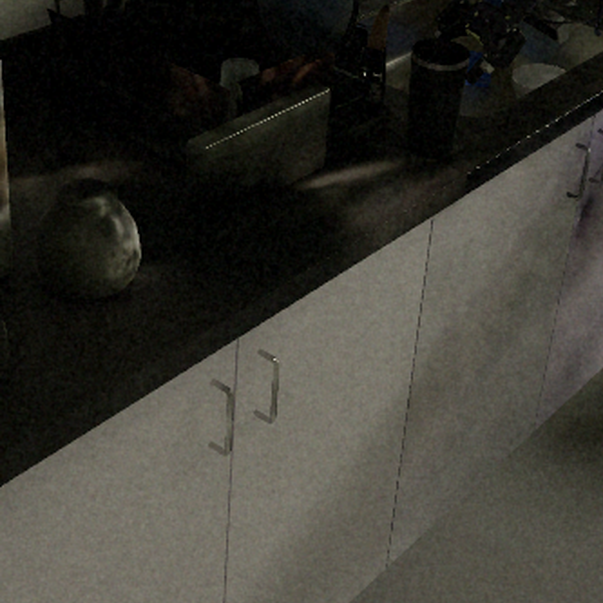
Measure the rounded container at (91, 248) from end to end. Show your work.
Physical size ≈ 14.3 cm
Edge pixels: (86, 177), (86, 298)
Apparent size = 298 − 177 = 121 px
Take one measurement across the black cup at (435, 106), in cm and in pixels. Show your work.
Physical size ≈ 7.5 cm
Edge pixels: (409, 104), (459, 109)
Apparent size = √((459 − 409)² + (109 − 104)²) = 50 px
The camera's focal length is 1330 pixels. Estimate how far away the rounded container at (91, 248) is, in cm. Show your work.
Distance from the camera = focal length × physical size ÷ apparent size = 1330 × 14.3 ÷ 121 = 157.2 cm
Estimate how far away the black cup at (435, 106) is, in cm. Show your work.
Distance from the camera = focal length × physical size ÷ apparent size = 1330 × 7.5 ÷ 50 = 199.5 cm
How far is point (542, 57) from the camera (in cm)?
265.4
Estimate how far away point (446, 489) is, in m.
2.40
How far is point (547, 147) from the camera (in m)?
2.21
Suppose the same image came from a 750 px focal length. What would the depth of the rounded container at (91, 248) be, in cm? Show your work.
Distance from the camera = focal length × physical size ÷ apparent size = 750 × 14.3 ÷ 121 = 88.6 cm
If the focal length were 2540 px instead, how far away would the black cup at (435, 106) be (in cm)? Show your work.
Distance from the camera = focal length × physical size ÷ apparent size = 2540 × 7.5 ÷ 50 = 381.0 cm
